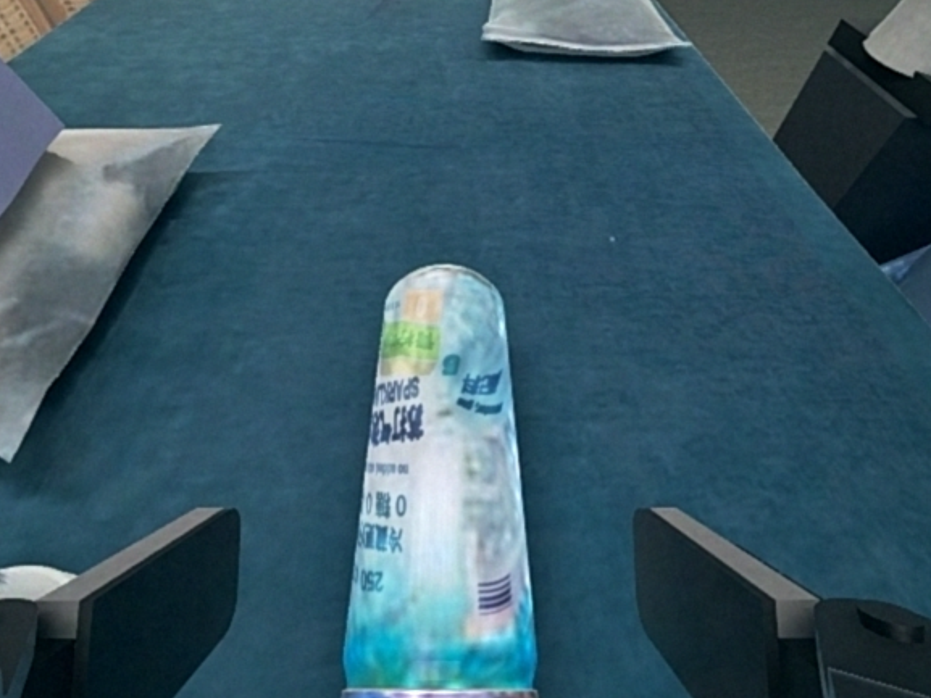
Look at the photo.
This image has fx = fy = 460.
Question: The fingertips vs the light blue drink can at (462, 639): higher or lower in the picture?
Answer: higher

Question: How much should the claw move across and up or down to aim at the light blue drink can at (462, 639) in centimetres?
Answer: right: 0.6 and down: 3.0

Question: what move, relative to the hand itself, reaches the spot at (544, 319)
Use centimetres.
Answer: right: 5.3, up: 6.0 and forward: 15.0

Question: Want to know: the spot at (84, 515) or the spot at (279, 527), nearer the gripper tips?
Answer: spot at (279, 527)

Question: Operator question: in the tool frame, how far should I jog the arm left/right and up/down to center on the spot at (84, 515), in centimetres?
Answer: left: 14.3 and down: 2.3

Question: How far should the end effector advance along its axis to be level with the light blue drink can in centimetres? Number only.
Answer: 2.6

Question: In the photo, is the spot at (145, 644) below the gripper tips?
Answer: yes

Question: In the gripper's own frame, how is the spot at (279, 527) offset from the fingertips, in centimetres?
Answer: left: 6.4, down: 2.7 and forward: 9.3

